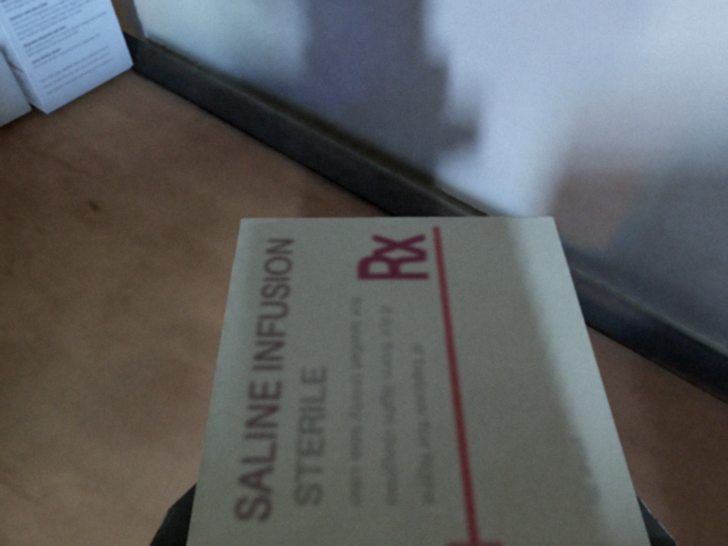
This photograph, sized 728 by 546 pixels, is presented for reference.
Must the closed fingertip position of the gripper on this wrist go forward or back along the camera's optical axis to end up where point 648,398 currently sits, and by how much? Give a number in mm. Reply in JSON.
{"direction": "forward", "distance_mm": 109}

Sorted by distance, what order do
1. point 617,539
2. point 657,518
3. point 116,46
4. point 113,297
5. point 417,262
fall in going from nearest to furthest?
point 617,539 < point 417,262 < point 657,518 < point 113,297 < point 116,46

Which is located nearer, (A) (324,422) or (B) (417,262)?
(A) (324,422)

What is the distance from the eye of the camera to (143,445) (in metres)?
0.218

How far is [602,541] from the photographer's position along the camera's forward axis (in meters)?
0.080

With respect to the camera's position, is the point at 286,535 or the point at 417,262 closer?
the point at 286,535

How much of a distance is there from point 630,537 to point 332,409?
0.045 m

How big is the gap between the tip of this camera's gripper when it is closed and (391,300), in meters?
0.035

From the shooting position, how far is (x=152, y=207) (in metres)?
0.296

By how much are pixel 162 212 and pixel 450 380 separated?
23.3 cm

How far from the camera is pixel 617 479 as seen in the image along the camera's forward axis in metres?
0.085

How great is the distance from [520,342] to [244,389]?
4.6 cm

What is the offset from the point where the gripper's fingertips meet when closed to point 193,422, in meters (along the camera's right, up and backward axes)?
(-0.071, -0.018, -0.107)

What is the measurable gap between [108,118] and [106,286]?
126 millimetres

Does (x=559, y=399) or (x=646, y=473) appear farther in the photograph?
(x=646, y=473)

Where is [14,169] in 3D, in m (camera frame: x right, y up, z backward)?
(-0.184, 0.055, -0.316)

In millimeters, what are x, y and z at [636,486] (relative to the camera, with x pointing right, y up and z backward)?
(94, -74, -206)

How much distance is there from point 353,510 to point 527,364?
36mm

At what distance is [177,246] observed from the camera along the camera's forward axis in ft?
0.915

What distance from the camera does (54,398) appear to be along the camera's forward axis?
0.231 metres

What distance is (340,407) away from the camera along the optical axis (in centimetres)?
9.2

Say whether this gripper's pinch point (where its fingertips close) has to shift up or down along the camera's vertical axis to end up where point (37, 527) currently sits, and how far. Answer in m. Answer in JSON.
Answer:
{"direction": "down", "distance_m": 0.048}

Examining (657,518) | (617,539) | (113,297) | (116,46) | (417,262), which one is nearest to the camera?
(617,539)

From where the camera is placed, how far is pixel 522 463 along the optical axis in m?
0.086

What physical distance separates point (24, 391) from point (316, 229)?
0.587 ft

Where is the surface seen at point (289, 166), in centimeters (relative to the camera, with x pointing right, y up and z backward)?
(-3.9, 5.6, -31.3)

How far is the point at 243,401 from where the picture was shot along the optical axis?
9.3 cm
